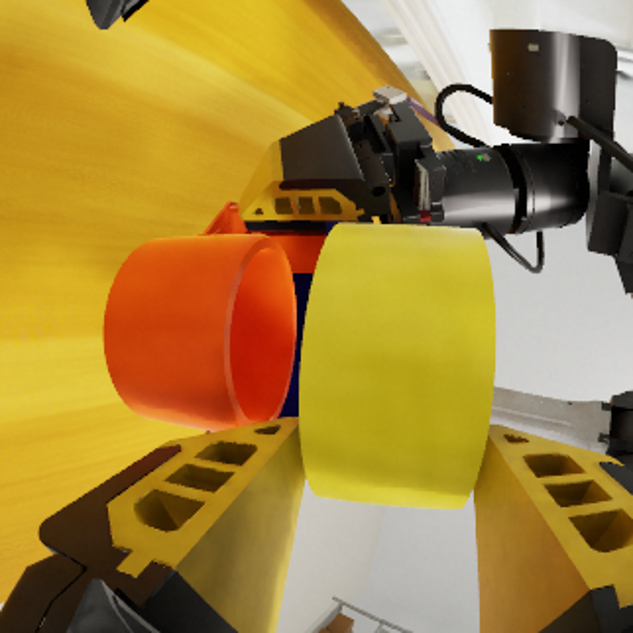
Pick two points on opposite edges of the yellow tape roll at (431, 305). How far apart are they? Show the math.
Real size ≈ 4.5 cm
Edge pixels: (301, 360), (495, 370)
Apparent size = √((495 − 301)² + (370 − 360)²) = 194 px
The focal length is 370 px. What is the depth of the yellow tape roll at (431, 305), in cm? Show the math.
Distance = focal length × real size / apparent size = 370 × 4.5 / 194 = 8.6 cm
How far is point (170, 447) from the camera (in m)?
0.068
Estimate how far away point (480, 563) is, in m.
0.073
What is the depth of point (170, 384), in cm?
10.0
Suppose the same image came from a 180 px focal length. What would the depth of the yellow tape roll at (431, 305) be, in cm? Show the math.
Distance = focal length × real size / apparent size = 180 × 4.5 / 194 = 4.2 cm
